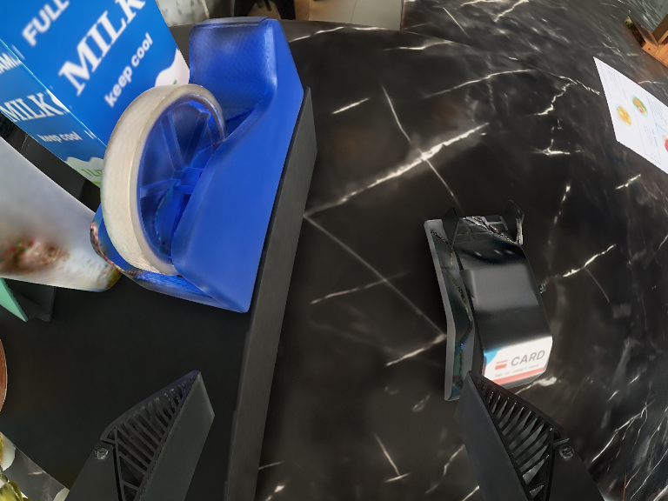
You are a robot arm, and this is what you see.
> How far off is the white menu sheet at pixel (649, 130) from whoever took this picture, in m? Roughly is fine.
About 0.34 m from the camera.
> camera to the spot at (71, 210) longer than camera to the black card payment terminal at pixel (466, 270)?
no
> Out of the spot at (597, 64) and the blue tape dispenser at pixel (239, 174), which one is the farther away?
That's the spot at (597, 64).
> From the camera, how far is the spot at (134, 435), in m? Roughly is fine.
It's roughly 0.08 m from the lens.
